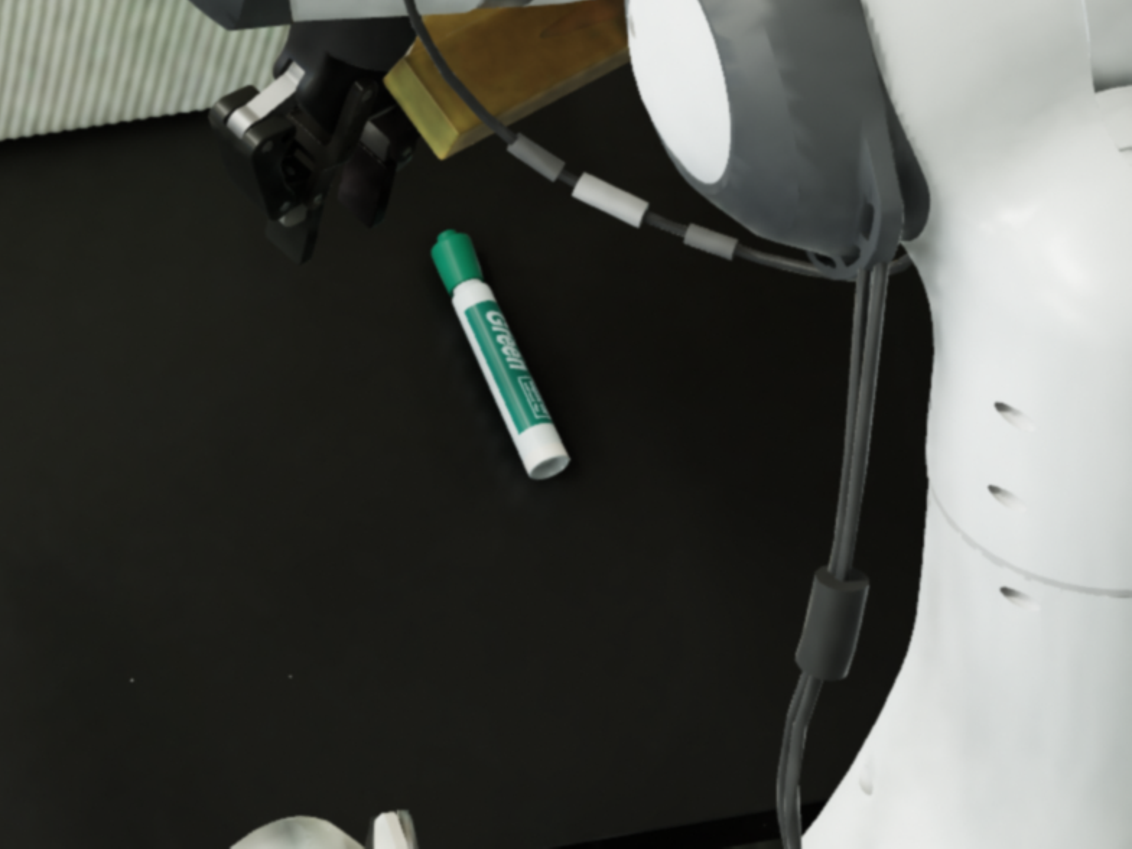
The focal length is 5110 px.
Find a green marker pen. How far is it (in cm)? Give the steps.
Pixel: (542, 448)
Endpoints: (466, 281), (552, 475)
Apparent span = sqrt((552 - 466)^2 + (475 - 281)^2) = 212 px
Physical span ≈ 9.4 cm
Depth = focal length * physical span / apparent span = 5110 * 9.4 / 212 = 226.6 cm
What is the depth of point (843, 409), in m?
2.204
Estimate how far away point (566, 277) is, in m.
2.223
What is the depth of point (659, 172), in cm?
226.1
